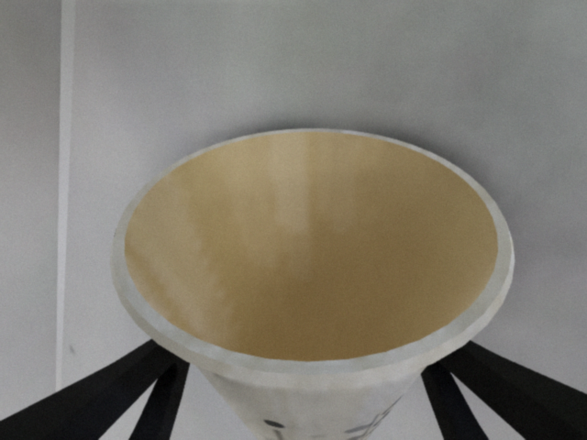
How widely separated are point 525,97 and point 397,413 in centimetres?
16.3

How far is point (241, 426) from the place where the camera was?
0.740ft

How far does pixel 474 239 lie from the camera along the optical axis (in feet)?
0.219

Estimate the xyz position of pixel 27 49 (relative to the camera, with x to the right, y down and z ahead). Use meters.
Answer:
(-0.111, -0.071, 0.119)

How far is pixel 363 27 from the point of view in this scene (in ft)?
0.294

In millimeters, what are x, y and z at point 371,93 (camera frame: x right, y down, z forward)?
(26, -43, 97)

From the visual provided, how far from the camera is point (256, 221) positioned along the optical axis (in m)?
0.115

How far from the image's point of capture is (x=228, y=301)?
113mm

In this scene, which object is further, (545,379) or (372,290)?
(372,290)

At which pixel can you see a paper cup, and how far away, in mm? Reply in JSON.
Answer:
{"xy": [381, 281], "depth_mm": 113}

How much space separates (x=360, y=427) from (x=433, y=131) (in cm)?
9.0

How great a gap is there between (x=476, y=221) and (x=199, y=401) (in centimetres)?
25.1

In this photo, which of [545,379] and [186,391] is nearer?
[545,379]

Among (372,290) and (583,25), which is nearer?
(583,25)

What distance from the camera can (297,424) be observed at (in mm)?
60

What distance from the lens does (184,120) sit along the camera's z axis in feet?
0.414

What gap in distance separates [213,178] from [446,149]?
0.080 metres

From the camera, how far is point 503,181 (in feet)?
0.309
